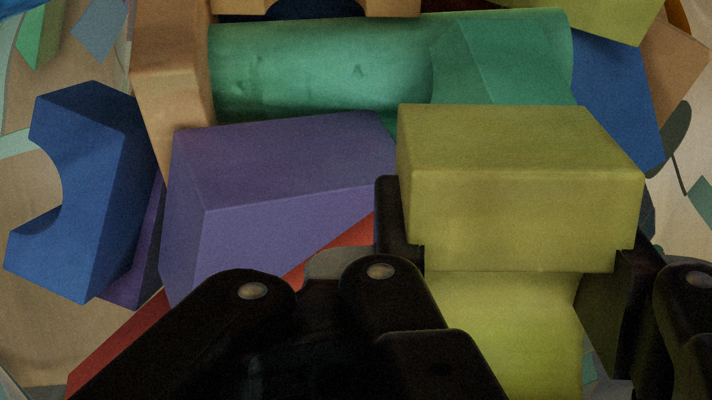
1. Is the blue arch at x=96, y=149 on the gripper's right or left side?
left
2. The blue arch at x=96, y=149: how far in front of the fingers, along the direction the hand points, in m? Just the number.
0.129
